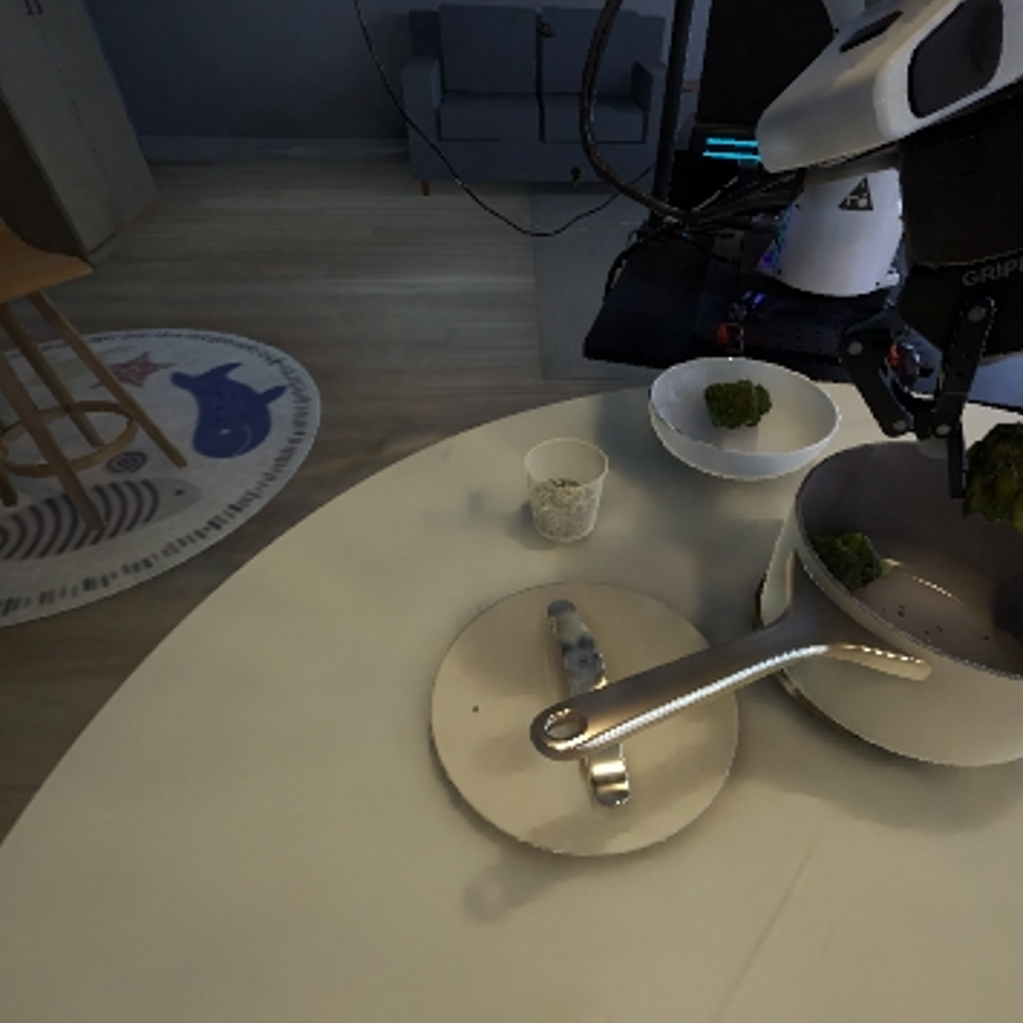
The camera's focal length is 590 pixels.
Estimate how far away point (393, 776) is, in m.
0.366
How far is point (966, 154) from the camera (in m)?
0.210
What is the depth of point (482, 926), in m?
0.310
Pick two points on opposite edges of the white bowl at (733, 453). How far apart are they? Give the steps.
Actual size ≈ 18.0 cm
Opposite edges: (651, 417), (837, 417)
Size in the image = 837 − 651 = 186 px
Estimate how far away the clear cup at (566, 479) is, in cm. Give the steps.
Actual size ≈ 9.0 cm
Opposite edges: (566, 438), (566, 541)
Size in the image = 541 − 438 = 103 px
Distance = focal length × actual size ÷ size in the image = 590 × 9.0 ÷ 103 = 51.6 cm
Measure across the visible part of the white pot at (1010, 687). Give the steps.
Actual size ≈ 19.7 cm
Opposite edges: (856, 734), (860, 444)
Size in the image = √((860 − 856)² + (734 − 444)²) = 290 px
